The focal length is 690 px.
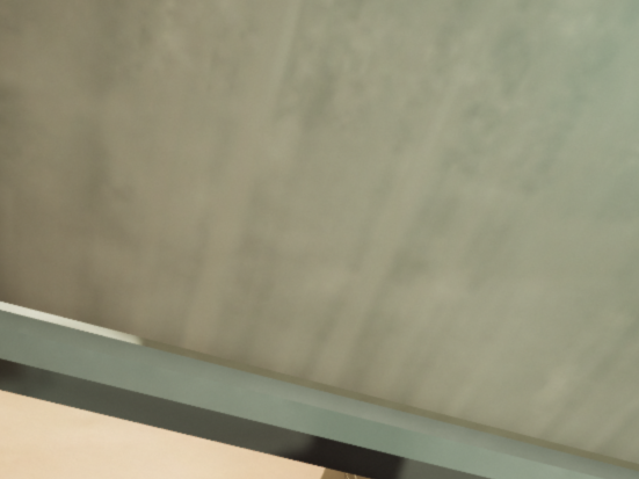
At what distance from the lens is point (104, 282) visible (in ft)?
0.21

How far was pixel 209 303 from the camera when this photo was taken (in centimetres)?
6.4

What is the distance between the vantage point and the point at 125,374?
2.68 inches

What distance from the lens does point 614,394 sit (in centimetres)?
6.6

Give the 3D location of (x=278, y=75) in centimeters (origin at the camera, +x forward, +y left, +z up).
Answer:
(4.9, 0.3, 1.2)

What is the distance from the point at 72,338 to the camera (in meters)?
0.07

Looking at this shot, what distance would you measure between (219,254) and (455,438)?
0.102 ft

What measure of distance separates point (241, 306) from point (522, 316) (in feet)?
0.08

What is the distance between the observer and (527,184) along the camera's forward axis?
5.3 cm

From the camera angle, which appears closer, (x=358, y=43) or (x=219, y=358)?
(x=358, y=43)

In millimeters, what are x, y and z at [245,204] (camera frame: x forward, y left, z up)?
(56, 6, 3)

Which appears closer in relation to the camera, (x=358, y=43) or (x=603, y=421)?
(x=358, y=43)

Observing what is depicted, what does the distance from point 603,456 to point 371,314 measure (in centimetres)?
3.1

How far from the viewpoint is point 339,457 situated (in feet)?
0.26

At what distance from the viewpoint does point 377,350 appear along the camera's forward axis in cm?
6.6

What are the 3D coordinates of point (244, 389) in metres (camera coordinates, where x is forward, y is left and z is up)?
(0.068, 0.007, -0.015)

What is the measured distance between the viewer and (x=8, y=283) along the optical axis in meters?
0.07

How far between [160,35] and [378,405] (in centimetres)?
4.1

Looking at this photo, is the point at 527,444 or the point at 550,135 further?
the point at 527,444

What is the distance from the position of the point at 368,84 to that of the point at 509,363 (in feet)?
0.10

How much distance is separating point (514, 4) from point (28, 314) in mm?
51
